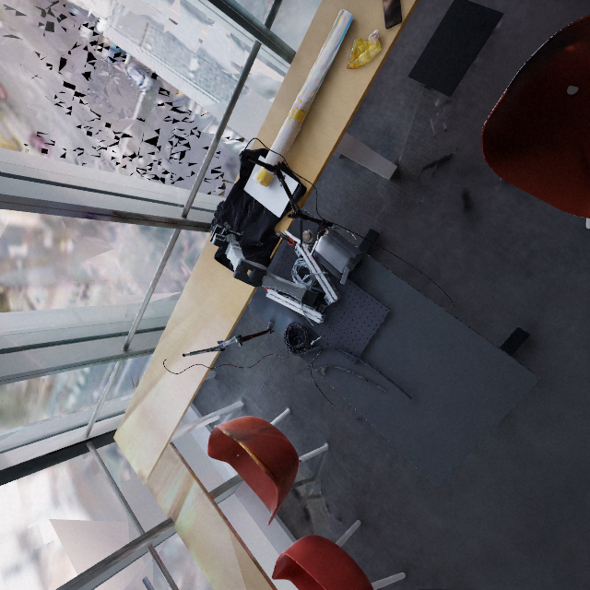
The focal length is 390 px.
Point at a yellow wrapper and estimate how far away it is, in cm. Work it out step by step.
Pixel: (362, 55)
Edges: (356, 38), (369, 60)
Size in pixels = sqrt((369 - 356)^2 + (60 - 38)^2) = 26 px
Actual size ≈ 11.2 cm
Distance = focal length * actual size / size in pixels = 390 * 11.2 / 26 = 168.0 cm
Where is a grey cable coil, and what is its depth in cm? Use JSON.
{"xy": [312, 276], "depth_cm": 183.3}
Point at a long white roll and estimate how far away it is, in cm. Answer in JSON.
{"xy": [335, 35], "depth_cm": 175.3}
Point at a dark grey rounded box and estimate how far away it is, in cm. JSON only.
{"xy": [344, 251], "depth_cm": 168.3}
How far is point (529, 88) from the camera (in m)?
1.601
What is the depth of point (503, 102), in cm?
154.7
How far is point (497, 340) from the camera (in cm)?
216.1
